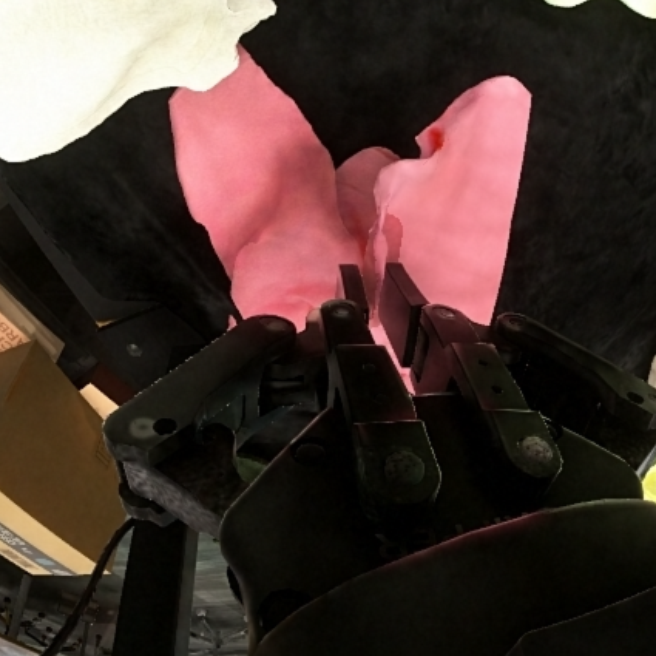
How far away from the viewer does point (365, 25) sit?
16.6 cm.
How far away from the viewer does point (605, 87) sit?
19.1 cm.
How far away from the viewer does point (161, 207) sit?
20.6 cm.
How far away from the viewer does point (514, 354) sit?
12.6 cm.
